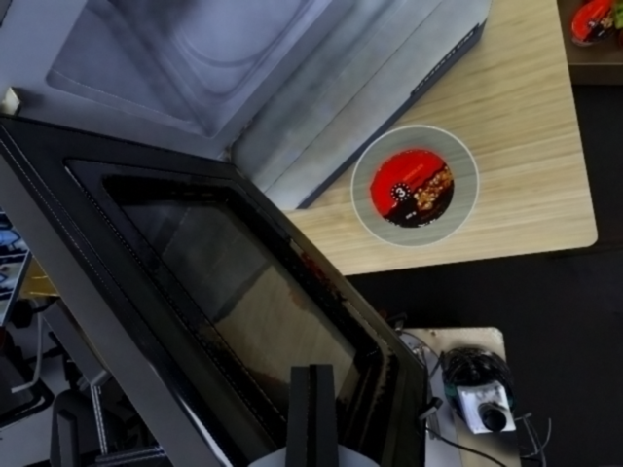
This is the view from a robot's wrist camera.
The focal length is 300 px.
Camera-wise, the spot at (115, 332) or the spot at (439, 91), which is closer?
The spot at (115, 332)

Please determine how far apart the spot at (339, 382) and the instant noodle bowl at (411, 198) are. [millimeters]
About 386 mm

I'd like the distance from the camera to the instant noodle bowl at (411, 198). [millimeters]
About 542 mm

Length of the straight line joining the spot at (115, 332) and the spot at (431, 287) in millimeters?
About 1398 mm

